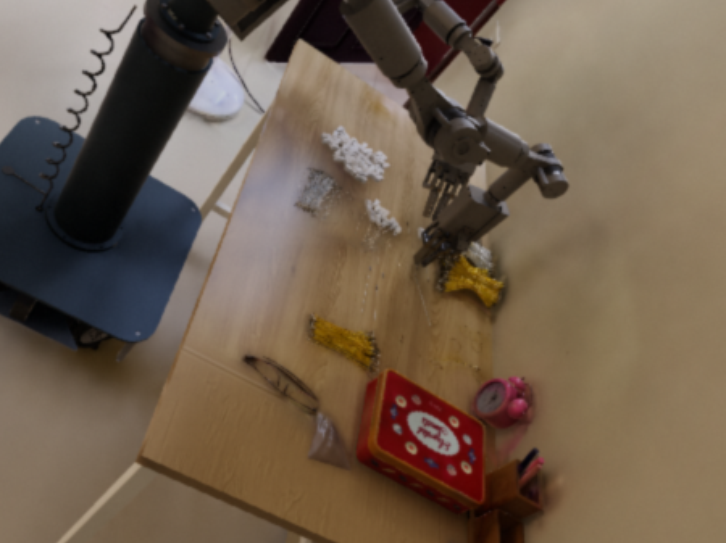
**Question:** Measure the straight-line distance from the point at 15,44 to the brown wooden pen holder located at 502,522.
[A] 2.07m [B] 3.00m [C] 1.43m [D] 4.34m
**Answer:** A

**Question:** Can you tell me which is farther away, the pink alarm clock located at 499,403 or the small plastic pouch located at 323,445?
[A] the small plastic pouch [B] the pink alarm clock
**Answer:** B

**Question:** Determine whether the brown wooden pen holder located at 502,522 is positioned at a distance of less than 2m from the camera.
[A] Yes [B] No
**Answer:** A

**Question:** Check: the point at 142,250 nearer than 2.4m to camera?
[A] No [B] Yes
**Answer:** B

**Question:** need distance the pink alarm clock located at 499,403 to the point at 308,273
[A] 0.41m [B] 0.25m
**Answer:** A

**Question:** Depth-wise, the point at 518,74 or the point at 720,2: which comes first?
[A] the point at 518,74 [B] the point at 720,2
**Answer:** B

